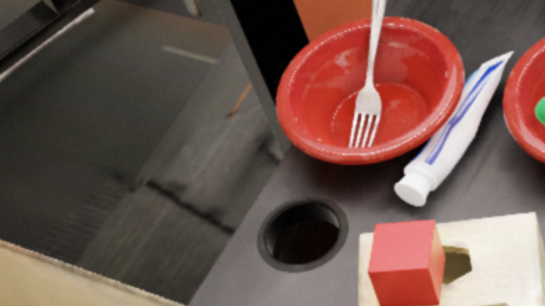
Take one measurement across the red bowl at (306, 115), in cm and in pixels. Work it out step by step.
Actual size: about 17.6 cm
Edges: (279, 120), (461, 60)
Size in the image = sqrt((461 - 279)^2 + (120 - 60)^2) = 192 px
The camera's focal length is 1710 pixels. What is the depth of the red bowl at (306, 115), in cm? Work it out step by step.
Distance from the camera = focal length * actual size / size in the image = 1710 * 17.6 / 192 = 156.8 cm
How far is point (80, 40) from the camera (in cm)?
288.0
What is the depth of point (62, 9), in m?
2.768
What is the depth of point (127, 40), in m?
2.848
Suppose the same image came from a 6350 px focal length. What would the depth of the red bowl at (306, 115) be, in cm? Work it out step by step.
Distance from the camera = focal length * actual size / size in the image = 6350 * 17.6 / 192 = 582.1 cm
